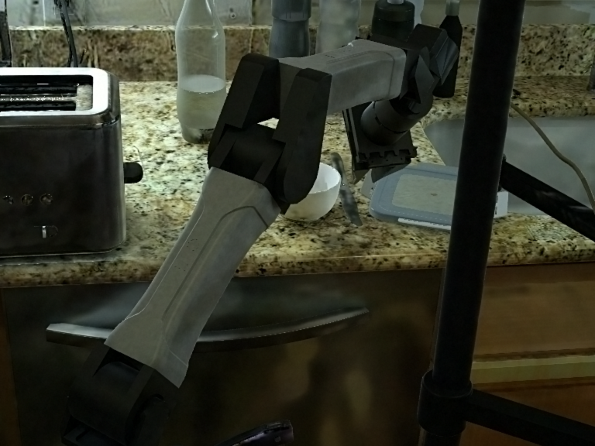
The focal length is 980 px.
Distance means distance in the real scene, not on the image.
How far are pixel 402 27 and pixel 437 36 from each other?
0.452m

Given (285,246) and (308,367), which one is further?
(308,367)

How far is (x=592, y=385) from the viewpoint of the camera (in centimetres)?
153.8

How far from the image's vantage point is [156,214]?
4.525ft

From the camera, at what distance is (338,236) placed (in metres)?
1.350

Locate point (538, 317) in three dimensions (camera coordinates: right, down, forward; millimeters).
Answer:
(354, 138, 1445)

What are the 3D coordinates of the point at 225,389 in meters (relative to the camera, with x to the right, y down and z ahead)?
(-0.105, 0.241, 1.421)

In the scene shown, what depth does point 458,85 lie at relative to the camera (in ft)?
6.127

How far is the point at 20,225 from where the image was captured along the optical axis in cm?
122.0

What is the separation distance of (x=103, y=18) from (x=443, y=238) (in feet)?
2.550

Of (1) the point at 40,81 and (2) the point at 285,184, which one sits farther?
(1) the point at 40,81

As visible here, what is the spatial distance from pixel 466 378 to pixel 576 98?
1206 mm

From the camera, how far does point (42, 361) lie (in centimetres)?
134.3

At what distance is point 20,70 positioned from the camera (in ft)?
4.236

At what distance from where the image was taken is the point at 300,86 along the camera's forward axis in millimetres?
908

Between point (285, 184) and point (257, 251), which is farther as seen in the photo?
point (257, 251)

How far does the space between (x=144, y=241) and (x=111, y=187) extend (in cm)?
11.6
